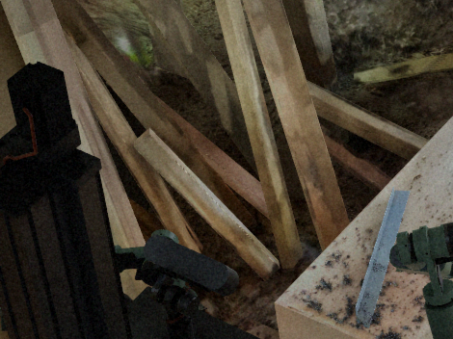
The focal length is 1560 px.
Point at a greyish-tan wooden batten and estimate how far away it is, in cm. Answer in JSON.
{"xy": [323, 106], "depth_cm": 377.7}
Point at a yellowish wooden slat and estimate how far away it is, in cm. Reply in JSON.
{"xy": [359, 75], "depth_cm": 410.5}
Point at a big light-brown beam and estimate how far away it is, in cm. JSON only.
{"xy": [271, 46], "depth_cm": 324.4}
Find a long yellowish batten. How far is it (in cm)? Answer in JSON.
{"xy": [237, 47], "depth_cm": 348.3}
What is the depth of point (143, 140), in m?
3.493
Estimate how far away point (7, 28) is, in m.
3.539
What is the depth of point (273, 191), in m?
3.578
